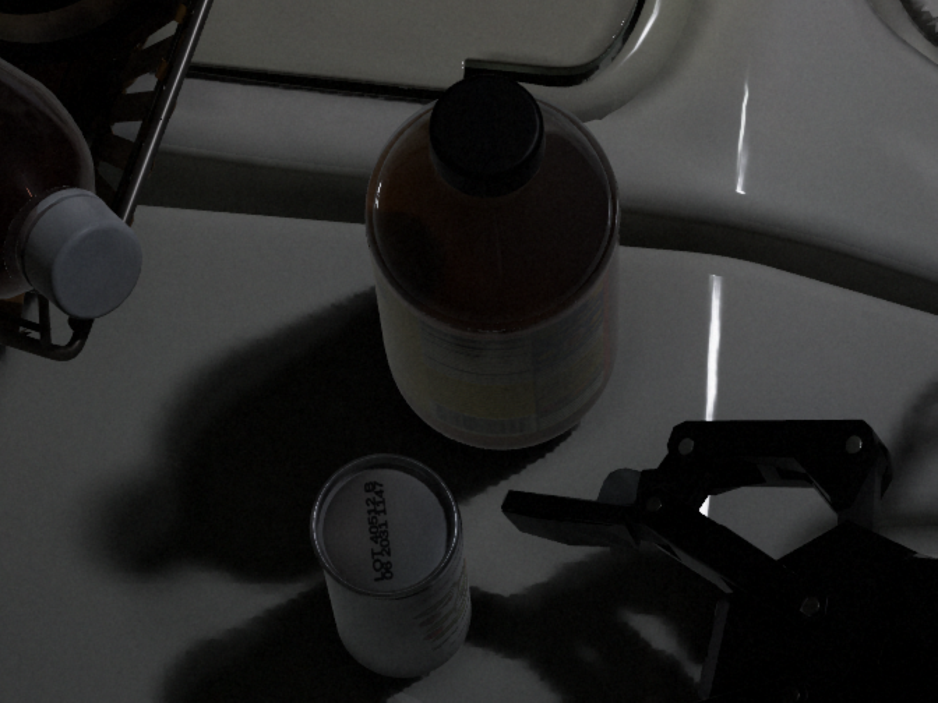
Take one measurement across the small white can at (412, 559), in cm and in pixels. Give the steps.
Physical size ≈ 4.2 cm
Edges: (326, 585), (464, 544)
Size in pixels = √((464 − 326)² + (585 − 544)²) = 144 px
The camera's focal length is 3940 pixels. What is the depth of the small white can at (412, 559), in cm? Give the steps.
Distance = focal length × physical size / size in pixels = 3940 × 4.2 / 144 = 114.9 cm
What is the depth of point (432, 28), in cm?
122.0
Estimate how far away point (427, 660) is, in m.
1.149
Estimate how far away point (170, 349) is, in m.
1.201
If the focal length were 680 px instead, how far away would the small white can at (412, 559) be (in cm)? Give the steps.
Distance = focal length × physical size / size in pixels = 680 × 4.2 / 144 = 19.8 cm
